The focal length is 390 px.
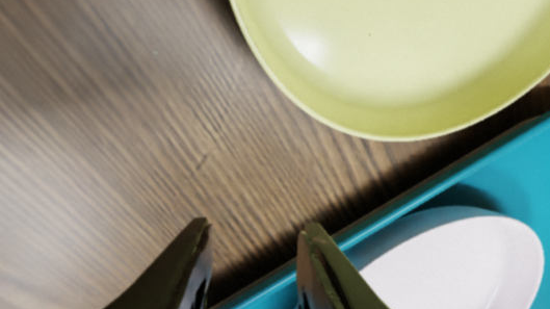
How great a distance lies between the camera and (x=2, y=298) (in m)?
0.164

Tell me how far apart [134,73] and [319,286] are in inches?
3.97

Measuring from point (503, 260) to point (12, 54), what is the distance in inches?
12.15

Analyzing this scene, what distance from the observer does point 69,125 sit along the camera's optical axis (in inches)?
5.32

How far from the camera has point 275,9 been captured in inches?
5.36

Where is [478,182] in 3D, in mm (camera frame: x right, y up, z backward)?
(117, -14, -238)

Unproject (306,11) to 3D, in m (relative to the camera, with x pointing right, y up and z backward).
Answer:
(0.011, 0.055, -0.141)

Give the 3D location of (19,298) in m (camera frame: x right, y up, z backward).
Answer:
(-0.110, -0.059, -0.167)

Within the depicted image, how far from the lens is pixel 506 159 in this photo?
237 millimetres

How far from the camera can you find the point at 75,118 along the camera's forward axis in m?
0.135

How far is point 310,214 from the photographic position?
8.10 inches

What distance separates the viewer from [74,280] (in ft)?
0.566

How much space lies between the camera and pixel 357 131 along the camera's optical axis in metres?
0.156

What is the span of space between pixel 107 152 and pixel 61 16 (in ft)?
0.175

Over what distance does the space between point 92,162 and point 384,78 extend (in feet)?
0.417

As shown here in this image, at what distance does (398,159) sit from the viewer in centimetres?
20.9

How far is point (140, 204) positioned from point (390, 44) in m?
0.126
